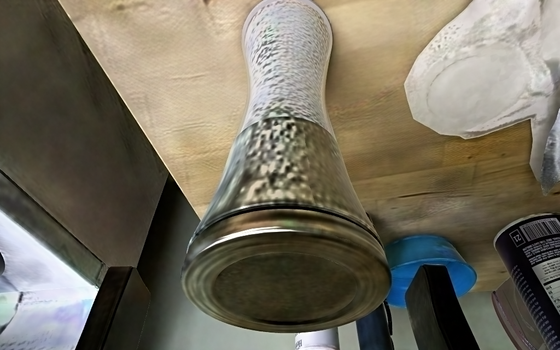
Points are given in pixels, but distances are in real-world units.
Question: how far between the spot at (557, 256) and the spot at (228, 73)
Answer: approx. 35.3 cm

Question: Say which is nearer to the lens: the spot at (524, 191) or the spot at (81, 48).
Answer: the spot at (524, 191)

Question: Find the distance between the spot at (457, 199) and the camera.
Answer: approx. 35.1 cm

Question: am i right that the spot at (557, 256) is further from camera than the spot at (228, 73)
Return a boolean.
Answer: true

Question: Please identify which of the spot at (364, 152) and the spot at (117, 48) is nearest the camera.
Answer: the spot at (117, 48)

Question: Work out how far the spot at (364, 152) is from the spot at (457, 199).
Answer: approx. 12.3 cm

